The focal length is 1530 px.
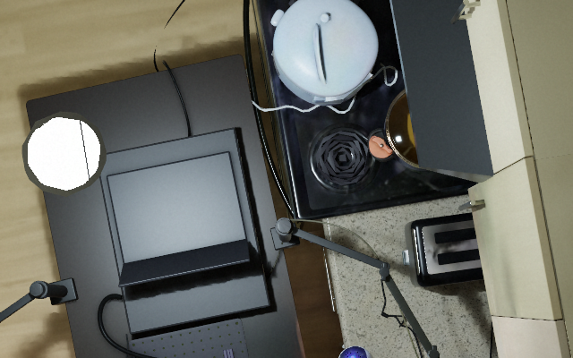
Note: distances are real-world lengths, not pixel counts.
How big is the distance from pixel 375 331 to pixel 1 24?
1.748 meters

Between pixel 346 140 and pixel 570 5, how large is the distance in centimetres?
138.6

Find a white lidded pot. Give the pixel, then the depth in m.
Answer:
[311,65], 3.812 m

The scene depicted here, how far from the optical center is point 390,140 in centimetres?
391.6

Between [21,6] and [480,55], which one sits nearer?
[480,55]

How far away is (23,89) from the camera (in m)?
4.982

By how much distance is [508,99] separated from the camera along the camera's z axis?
9.248ft

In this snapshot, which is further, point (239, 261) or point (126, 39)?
point (126, 39)

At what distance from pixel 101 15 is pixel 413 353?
1.659m

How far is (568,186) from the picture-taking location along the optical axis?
2744mm

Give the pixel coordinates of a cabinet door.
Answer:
(498, 230)

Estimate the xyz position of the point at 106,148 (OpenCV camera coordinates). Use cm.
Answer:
(-48.3, -8.3, 411.0)

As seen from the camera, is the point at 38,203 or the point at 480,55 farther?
the point at 38,203

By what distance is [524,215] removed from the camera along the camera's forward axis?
2.844 meters

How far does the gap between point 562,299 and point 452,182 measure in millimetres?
1348

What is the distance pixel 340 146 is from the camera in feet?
13.309

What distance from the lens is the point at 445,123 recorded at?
319.4 centimetres

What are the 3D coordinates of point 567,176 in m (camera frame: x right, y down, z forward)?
(0.504, -0.004, 2.746)

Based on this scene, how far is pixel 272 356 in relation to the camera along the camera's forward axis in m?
4.072
